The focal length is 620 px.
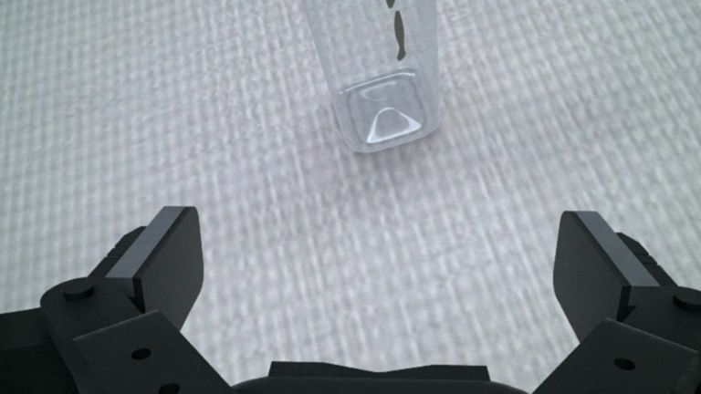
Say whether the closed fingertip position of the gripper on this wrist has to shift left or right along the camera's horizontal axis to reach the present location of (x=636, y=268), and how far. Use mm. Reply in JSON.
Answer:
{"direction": "right", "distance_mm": 46}

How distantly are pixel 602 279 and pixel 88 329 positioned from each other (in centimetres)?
9.1

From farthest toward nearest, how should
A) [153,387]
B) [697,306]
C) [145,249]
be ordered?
[145,249] > [697,306] > [153,387]

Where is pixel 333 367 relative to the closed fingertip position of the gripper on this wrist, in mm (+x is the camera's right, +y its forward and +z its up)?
(-9, -65, -15)

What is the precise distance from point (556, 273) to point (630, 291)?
0.038 m

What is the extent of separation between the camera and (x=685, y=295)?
0.326 feet

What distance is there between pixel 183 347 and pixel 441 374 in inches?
1.40

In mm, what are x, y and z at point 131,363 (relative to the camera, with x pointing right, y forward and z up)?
(-28, 78, -21)

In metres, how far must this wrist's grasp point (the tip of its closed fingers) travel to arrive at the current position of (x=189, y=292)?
0.047

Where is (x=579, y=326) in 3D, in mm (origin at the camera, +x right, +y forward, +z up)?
(48, 130, -27)

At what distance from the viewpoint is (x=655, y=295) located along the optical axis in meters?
0.102

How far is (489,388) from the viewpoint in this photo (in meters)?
0.083

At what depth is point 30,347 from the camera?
0.099 meters

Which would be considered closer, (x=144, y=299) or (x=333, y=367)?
(x=333, y=367)

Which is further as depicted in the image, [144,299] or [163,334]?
[144,299]

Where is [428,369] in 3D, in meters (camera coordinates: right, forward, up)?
(0.011, 0.088, -0.025)

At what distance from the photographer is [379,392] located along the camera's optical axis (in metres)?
0.082

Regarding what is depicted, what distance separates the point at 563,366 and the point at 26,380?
83 mm

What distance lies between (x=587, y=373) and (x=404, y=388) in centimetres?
2.3

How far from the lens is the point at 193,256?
0.143 m

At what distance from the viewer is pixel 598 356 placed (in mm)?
79

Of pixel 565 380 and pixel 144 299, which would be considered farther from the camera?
pixel 144 299

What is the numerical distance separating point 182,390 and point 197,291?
2.97 inches

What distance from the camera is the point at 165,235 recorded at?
0.417ft

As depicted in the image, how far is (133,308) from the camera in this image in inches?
3.91

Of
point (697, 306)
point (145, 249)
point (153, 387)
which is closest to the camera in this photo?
point (153, 387)
